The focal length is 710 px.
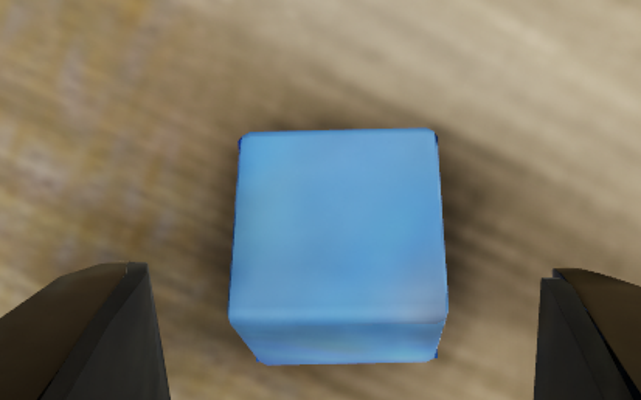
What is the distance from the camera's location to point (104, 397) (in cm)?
7.9

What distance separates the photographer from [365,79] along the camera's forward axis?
106 mm

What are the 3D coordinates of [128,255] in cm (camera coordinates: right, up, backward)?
(-3.1, -0.9, -11.9)

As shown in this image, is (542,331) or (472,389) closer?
(542,331)

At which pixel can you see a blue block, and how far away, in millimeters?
[342,258], 99 millimeters

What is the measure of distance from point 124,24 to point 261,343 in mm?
51

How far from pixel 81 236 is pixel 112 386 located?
0.043m

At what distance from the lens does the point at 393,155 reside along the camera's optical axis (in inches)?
4.13

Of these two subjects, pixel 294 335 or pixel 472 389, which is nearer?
pixel 294 335

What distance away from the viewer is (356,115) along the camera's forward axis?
0.108 meters

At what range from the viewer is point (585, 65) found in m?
0.103

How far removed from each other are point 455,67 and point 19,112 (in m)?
0.067

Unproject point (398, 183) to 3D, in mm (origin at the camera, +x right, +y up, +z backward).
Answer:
(11, 2, -103)

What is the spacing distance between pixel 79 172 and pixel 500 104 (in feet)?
0.217

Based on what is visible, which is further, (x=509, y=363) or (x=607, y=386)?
(x=509, y=363)

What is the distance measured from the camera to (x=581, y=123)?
10.6cm

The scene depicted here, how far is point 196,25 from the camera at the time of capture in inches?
4.13

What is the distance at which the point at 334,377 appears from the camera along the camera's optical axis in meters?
0.125
